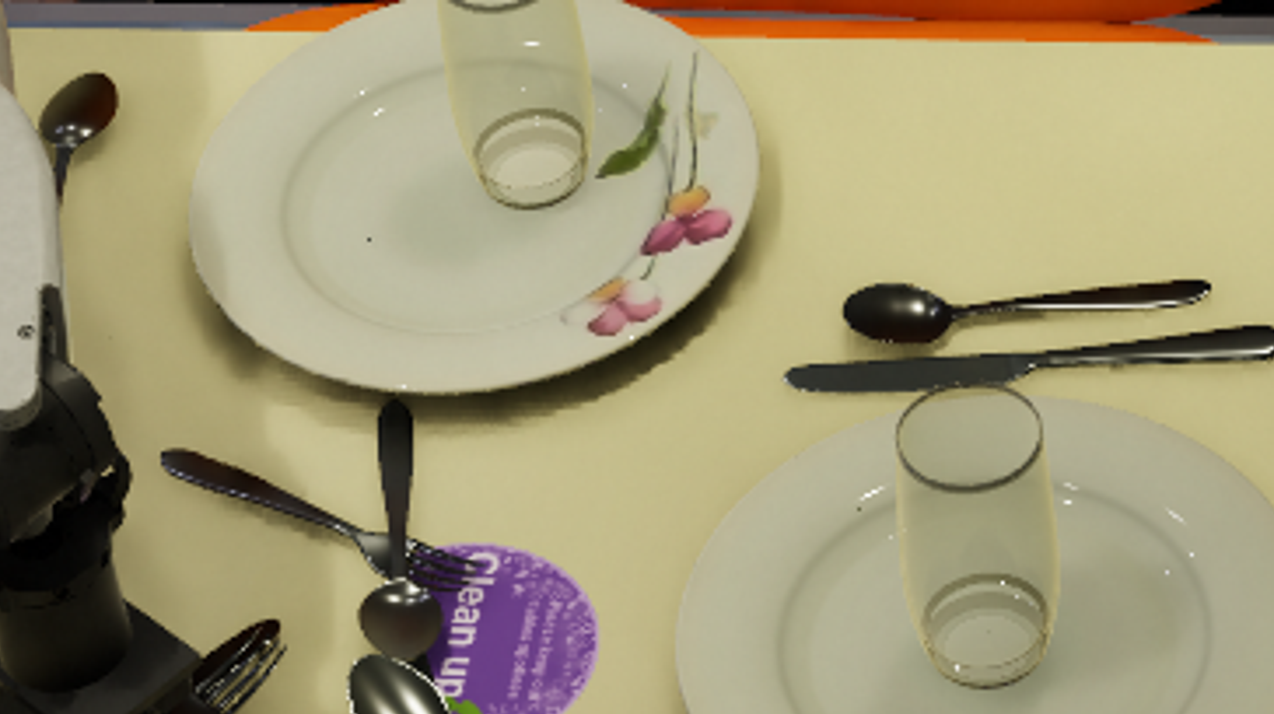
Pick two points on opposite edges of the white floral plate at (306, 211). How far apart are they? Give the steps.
Real size ~ 27.2 cm
Opposite edges: (189, 197), (755, 197)
Size in the image = 755 - 189 = 566 px
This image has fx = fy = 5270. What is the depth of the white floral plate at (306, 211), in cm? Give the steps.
Depth = focal length * real size / size in the image = 5270 * 27.2 / 566 = 253.3 cm
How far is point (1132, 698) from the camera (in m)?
2.250
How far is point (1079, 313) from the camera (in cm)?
241.5
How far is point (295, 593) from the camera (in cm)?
238.1
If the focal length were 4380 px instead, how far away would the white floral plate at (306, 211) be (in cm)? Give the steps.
Depth = focal length * real size / size in the image = 4380 * 27.2 / 566 = 210.5 cm
